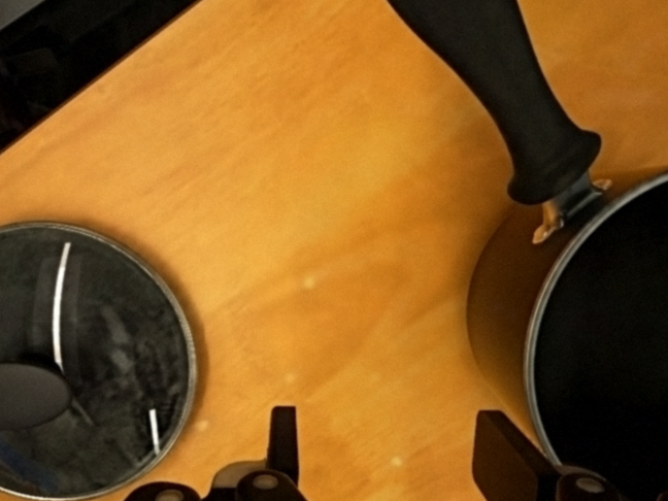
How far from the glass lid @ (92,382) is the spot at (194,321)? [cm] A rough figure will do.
Approximately 6 centimetres
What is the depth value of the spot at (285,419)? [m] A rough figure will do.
Approximately 0.14 metres
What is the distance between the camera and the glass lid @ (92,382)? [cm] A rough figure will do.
Approximately 29 centimetres
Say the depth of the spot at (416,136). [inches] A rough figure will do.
Approximately 12 inches
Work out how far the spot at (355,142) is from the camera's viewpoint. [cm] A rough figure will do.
Approximately 31 centimetres
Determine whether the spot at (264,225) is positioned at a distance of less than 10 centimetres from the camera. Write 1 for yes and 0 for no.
0
